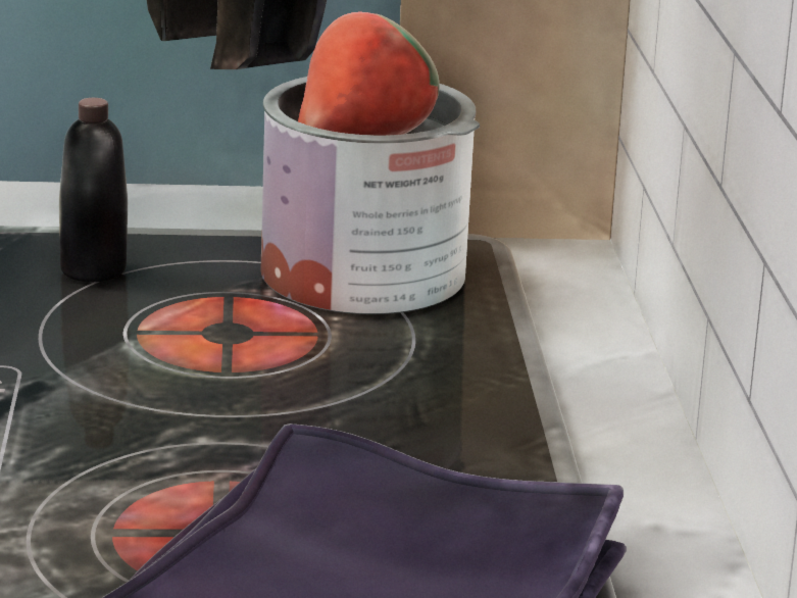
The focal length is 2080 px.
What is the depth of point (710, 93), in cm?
55.1
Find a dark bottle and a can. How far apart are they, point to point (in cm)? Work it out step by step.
Dark bottle: at (90, 234), depth ≈ 62.1 cm
Can: at (408, 240), depth ≈ 61.0 cm
Offset in the image plane ≈ 9.5 cm
Depth offset = 62.1 - 61.0 = 1.1 cm
Total distance = sqrt(offset in the image plane^2 + depth offset^2) = sqrt(9.5^2 + 1.1^2) = 9.6 cm
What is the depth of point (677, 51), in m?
0.595
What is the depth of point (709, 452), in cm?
54.3
